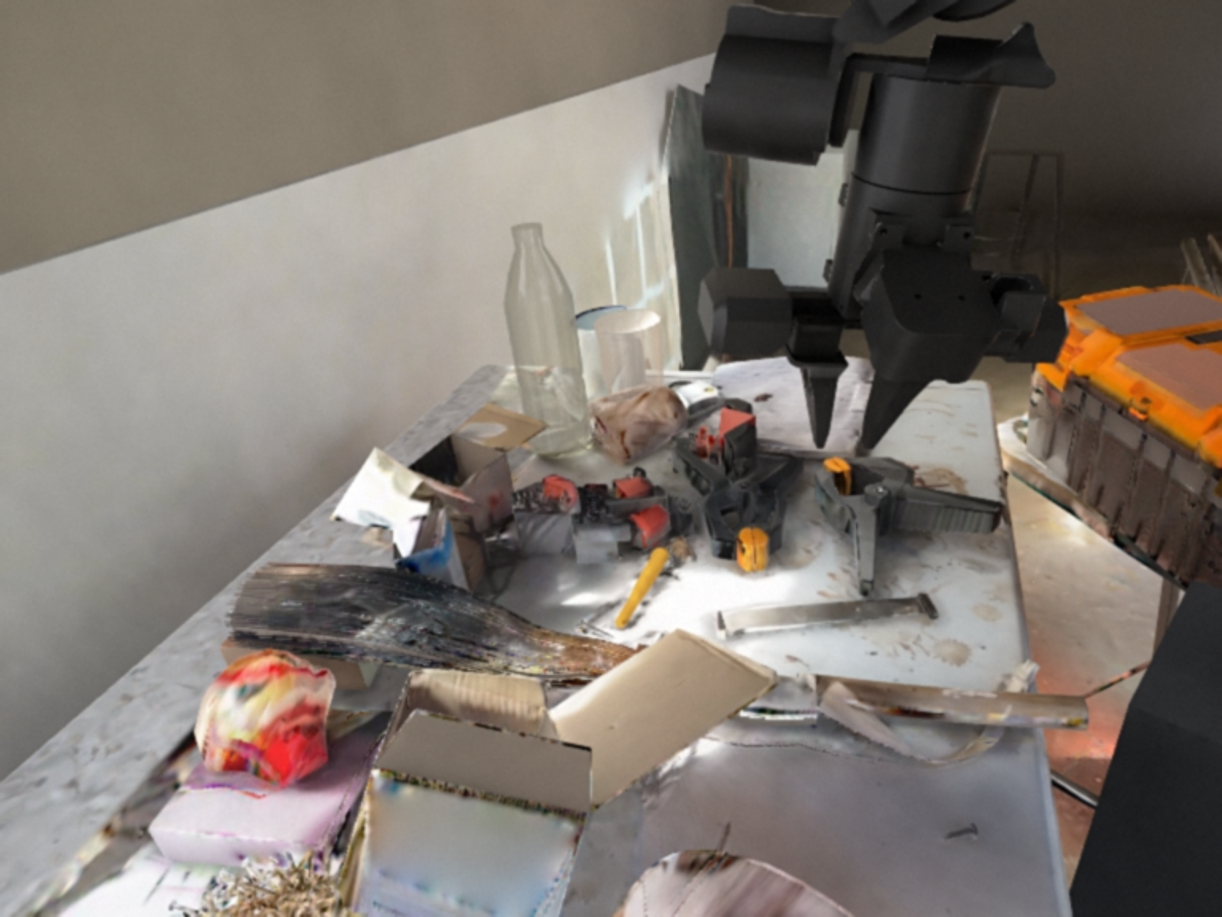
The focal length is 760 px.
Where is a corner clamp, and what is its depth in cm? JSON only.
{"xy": [538, 508], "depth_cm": 60.4}
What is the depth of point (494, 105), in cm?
131.6
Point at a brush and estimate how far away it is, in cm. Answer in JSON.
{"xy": [455, 636], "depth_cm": 44.4}
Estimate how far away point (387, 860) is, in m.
0.268
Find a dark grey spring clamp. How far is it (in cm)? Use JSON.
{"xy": [877, 502], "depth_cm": 57.4}
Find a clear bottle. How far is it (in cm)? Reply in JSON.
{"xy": [554, 339], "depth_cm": 70.3}
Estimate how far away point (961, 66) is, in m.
0.323
